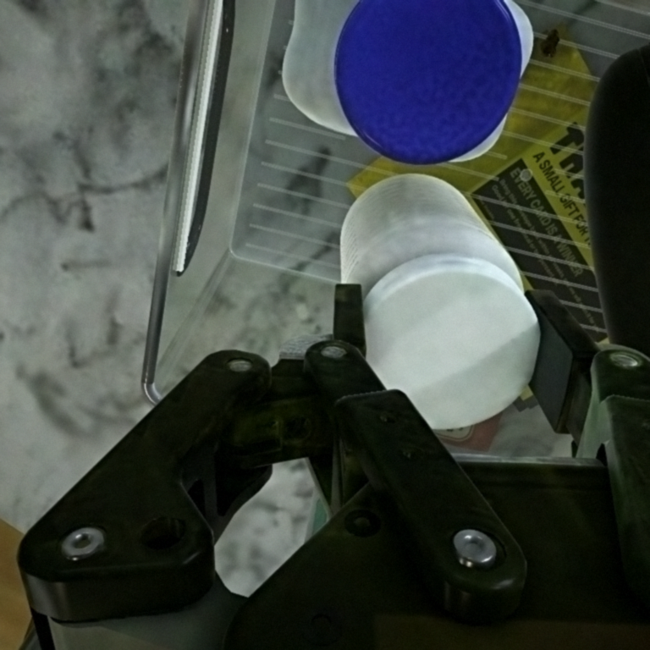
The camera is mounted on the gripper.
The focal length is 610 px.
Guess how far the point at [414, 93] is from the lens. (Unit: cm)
12.9
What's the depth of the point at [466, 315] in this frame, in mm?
149
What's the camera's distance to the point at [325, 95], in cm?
15.1
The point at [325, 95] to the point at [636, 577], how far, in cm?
12.2
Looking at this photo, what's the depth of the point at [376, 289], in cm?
15.5
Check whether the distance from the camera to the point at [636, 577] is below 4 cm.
No
